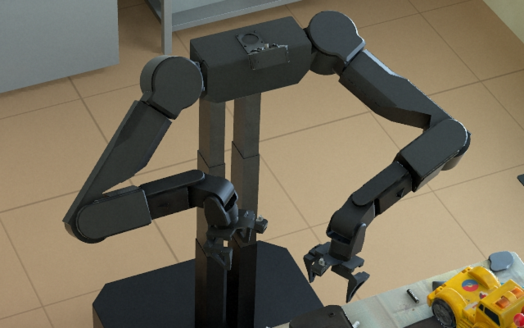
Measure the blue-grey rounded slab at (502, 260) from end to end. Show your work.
Actual size ≈ 6.0 cm
Edge pixels: (490, 263), (514, 259)
Apparent size = √((514 − 490)² + (263 − 259)²) = 24 px
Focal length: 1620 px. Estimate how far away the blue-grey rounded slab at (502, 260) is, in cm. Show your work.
Depth = focal length × actual size ÷ apparent size = 1620 × 6.0 ÷ 24 = 405.0 cm
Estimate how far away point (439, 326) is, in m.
3.775
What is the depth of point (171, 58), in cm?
365.0
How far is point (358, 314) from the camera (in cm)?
384.1
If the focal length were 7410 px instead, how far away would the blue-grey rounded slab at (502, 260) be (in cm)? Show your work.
Depth = focal length × actual size ÷ apparent size = 7410 × 6.0 ÷ 24 = 1852.5 cm
